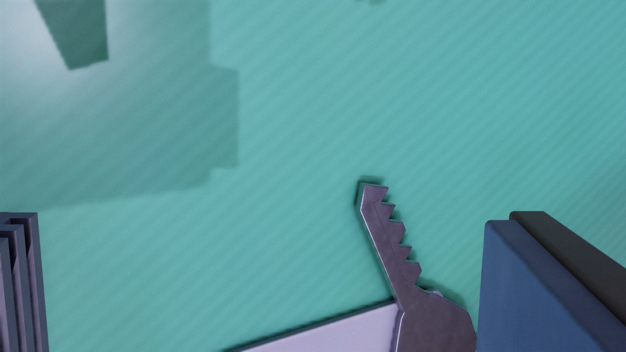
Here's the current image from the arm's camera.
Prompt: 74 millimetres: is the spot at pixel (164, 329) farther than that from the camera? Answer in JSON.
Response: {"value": true}

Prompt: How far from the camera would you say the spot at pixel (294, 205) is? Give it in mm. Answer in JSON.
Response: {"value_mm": 155}

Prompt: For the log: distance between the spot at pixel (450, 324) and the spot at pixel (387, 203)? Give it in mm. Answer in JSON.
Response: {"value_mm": 38}

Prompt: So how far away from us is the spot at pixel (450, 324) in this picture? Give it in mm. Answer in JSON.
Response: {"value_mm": 177}

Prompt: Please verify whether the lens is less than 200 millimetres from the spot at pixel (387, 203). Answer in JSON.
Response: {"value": true}

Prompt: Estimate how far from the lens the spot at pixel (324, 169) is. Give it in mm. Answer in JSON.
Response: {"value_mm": 156}

